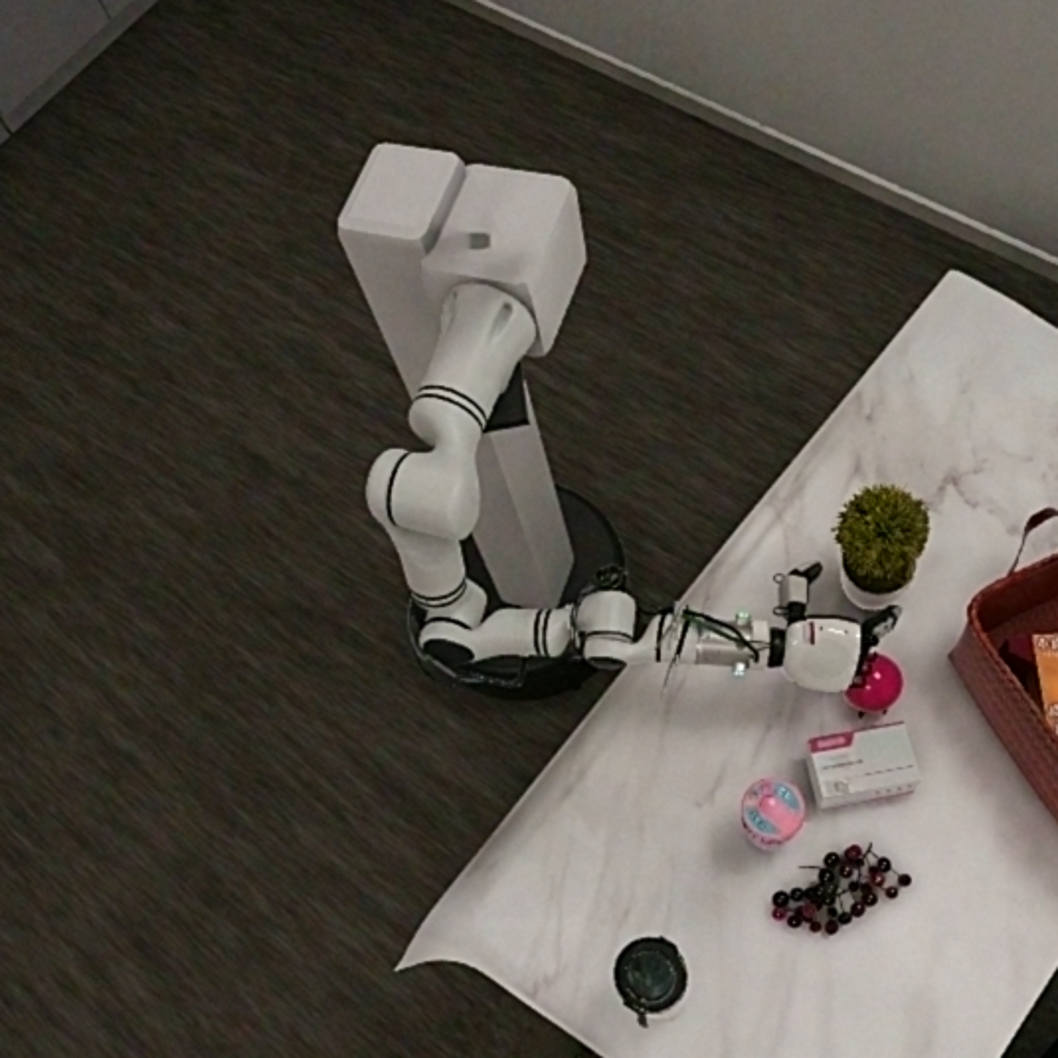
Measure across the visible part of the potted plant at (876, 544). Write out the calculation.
Actual span ≈ 11.6 cm
Endpoints: (830, 528), (917, 559)
Apparent span = sqrt((917 - 830)^2 + (559 - 528)^2) = 92 px
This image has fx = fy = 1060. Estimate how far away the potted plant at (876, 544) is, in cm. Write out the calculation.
Distance = focal length * actual span / apparent span = 1060 * 11.6 / 92 = 133.7 cm
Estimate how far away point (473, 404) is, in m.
1.16
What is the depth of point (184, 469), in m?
2.63
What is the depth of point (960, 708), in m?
1.40
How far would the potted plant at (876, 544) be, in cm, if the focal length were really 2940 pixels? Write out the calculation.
Distance = focal length * actual span / apparent span = 2940 * 11.6 / 92 = 370.7 cm
